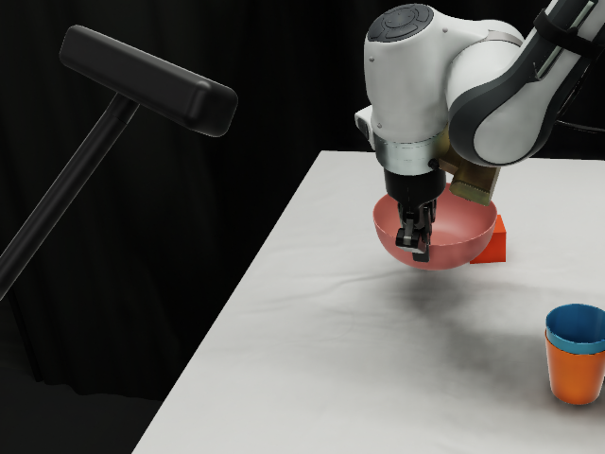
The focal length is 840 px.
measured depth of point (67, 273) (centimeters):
241.0
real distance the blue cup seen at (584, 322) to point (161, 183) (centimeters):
134.2
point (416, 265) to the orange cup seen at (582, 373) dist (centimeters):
26.4
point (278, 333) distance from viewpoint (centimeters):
118.2
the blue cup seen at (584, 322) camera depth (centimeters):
100.8
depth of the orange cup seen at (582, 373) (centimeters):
96.3
